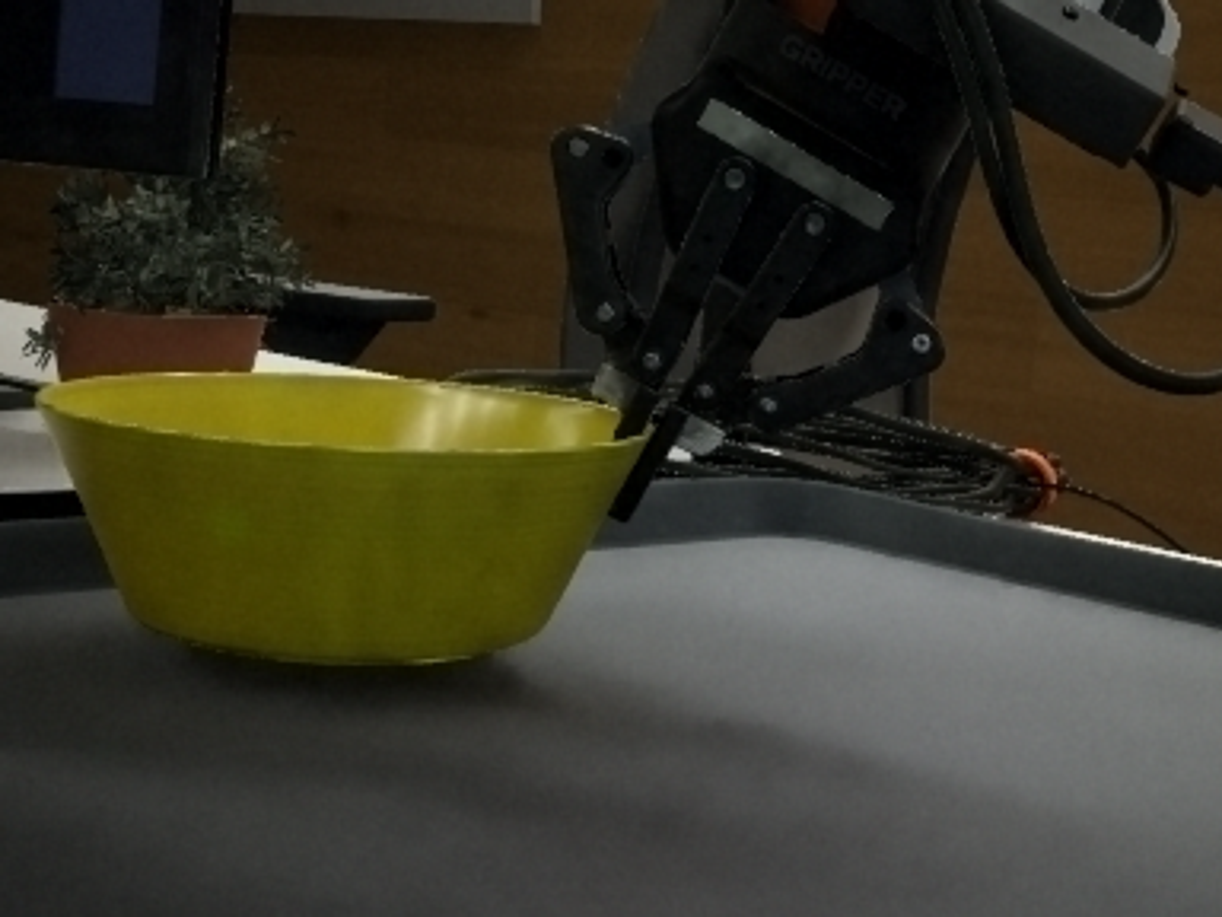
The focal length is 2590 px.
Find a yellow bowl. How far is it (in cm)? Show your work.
Position in the image: (377, 517)
Opposite edges: (83, 506), (594, 533)
Apparent size = √((594 - 83)² + (533 - 506)²) = 512 px
Physical size ≈ 14.1 cm
Depth = focal length × physical size / apparent size = 2590 × 14.1 / 512 = 71.3 cm
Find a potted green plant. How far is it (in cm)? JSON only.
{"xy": [157, 253], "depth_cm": 106.4}
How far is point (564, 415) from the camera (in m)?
0.819
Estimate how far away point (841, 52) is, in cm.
70.4
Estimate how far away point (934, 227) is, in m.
2.242
